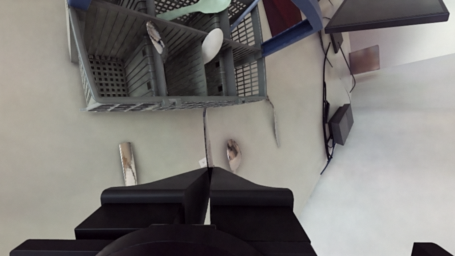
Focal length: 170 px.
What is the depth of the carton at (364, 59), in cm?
110.1
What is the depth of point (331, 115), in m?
0.854
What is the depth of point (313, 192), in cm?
66.5
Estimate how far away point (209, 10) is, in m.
0.229
